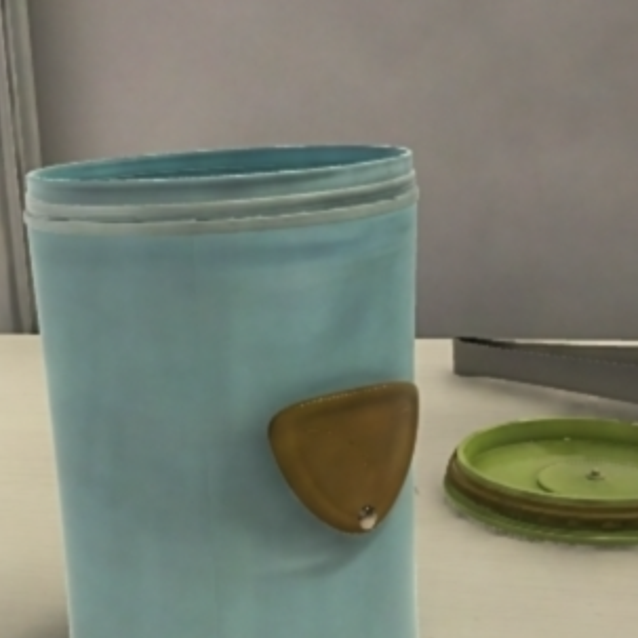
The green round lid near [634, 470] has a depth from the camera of 46.6cm.
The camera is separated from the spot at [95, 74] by 84.6cm.
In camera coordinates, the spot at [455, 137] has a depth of 80.7cm.
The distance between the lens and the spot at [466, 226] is 81.9cm.
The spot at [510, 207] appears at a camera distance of 81.0cm.
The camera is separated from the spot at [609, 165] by 79.2cm.
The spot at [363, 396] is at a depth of 26.6cm.
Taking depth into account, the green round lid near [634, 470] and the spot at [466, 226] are 37.7cm apart.
